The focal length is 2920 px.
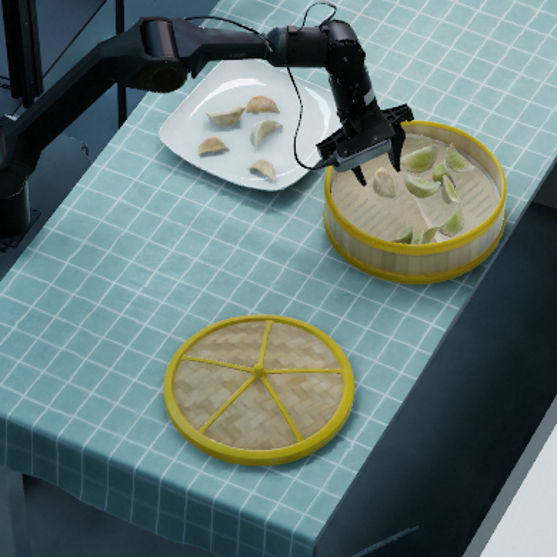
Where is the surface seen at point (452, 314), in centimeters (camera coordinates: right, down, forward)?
(24.2, 5.1, 406.9)

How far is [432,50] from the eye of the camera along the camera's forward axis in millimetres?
4435

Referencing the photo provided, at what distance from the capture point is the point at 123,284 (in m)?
4.116

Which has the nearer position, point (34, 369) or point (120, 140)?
point (34, 369)

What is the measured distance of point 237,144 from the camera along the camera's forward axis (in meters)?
4.293

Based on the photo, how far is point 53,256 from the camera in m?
4.154

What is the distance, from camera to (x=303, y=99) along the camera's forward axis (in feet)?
14.291

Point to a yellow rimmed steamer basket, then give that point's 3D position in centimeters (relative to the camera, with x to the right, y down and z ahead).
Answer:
[373, 257], at (13.3, -2.9, 409.8)

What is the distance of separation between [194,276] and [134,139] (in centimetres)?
29.0

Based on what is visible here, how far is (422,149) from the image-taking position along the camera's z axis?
4218mm

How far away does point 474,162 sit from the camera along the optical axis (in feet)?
13.864

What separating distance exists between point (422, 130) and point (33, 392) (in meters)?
0.705

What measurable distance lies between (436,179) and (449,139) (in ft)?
0.254

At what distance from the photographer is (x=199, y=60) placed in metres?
3.966

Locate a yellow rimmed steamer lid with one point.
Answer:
(272, 364)

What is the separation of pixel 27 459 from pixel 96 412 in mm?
121

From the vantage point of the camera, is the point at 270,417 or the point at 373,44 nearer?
the point at 270,417

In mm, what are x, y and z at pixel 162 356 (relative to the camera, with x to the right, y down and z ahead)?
(-160, 107, 4027)
